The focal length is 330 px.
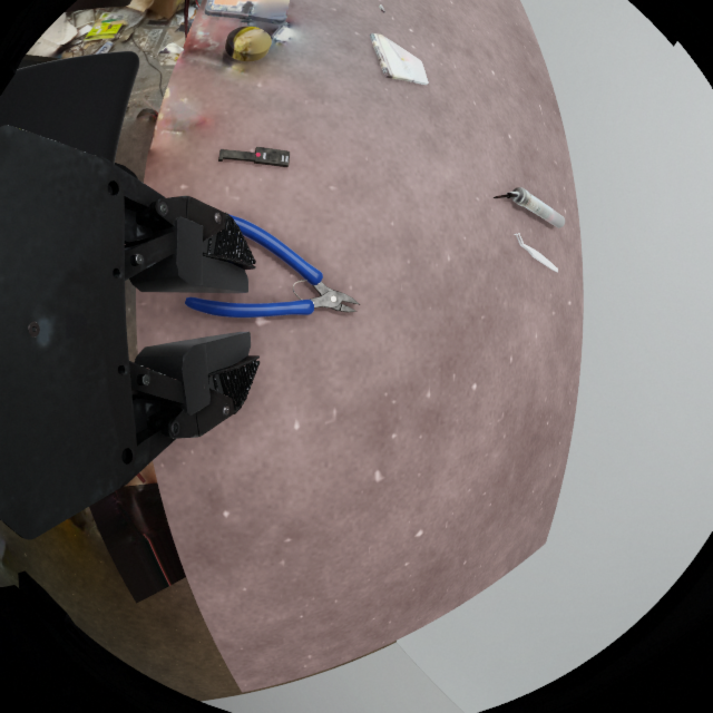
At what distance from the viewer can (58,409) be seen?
4.8 centimetres

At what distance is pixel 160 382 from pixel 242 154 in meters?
0.179

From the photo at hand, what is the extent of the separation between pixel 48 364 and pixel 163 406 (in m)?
0.075

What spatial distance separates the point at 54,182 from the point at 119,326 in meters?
0.039

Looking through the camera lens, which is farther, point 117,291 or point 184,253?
point 184,253

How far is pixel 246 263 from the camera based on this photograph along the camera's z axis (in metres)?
0.170

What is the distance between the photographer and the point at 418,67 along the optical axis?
0.251m

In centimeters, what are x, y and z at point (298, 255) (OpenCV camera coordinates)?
(-4.0, -6.9, 21.9)

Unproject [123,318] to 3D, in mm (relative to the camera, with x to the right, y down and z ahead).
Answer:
(-59, -10, 69)

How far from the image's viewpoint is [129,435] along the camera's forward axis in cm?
7.0

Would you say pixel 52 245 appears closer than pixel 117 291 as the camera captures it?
Yes

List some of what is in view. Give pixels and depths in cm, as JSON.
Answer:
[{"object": "yellow tin", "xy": [260, 42], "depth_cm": 17.4}, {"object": "blue handled pliers", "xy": [269, 309], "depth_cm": 21.3}, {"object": "black module", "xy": [282, 157], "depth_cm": 20.8}, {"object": "white trapezoidal block", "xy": [397, 64], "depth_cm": 23.9}]

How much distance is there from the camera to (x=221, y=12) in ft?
0.509

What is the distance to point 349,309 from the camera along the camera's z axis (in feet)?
0.802

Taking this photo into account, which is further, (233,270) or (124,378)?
(233,270)

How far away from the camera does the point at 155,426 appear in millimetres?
107

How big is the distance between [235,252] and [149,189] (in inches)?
2.54

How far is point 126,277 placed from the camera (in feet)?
0.269
